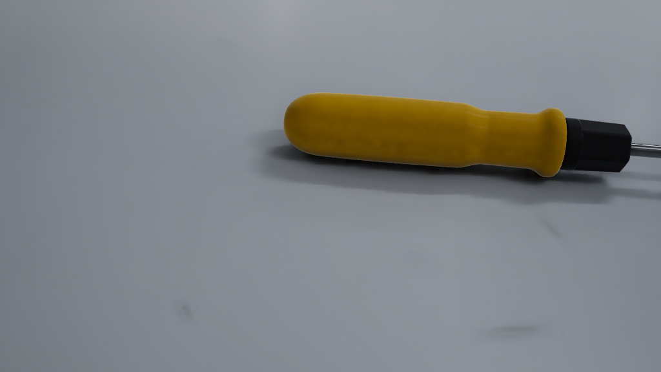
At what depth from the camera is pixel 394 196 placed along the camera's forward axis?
0.19 metres

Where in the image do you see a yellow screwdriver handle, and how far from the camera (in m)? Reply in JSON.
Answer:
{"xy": [528, 144], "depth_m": 0.190}

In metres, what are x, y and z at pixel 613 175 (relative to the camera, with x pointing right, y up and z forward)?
(0.081, 0.003, 0.203)

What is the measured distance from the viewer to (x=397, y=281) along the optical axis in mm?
157

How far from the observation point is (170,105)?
0.724ft

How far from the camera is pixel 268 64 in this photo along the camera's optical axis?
9.94 inches

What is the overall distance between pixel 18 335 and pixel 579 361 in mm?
110

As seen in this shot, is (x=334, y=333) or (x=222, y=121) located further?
(x=222, y=121)

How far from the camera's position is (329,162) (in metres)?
0.20

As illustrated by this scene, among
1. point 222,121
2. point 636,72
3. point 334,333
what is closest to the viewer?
point 334,333

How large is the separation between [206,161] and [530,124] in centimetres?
8.8

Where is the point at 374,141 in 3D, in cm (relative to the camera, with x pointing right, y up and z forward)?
(1.2, 1.2, 19.0)

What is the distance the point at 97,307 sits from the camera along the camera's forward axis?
0.472ft

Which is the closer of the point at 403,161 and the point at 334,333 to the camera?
the point at 334,333

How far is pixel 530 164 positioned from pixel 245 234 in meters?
0.08

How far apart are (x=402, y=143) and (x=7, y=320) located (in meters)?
0.10

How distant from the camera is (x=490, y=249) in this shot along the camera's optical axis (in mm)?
170

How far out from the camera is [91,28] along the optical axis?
269 millimetres
